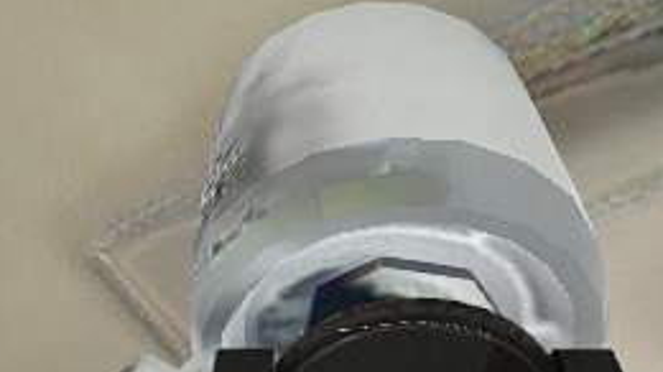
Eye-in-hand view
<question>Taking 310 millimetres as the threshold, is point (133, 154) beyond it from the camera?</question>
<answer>no</answer>
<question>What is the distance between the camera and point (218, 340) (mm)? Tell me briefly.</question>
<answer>The distance from the camera to point (218, 340) is 114 millimetres.</answer>
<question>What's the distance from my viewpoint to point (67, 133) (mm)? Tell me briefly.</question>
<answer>Point (67, 133) is at a depth of 154 millimetres.</answer>
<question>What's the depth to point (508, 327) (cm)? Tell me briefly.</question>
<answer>From the lens, point (508, 327) is about 9.5 centimetres away.</answer>
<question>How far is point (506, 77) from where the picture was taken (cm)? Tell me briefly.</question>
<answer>Point (506, 77) lies at roughly 13.2 centimetres from the camera.</answer>
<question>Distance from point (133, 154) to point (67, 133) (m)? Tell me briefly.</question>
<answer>A straight line from point (67, 133) to point (133, 154) would be 0.012 metres long.</answer>
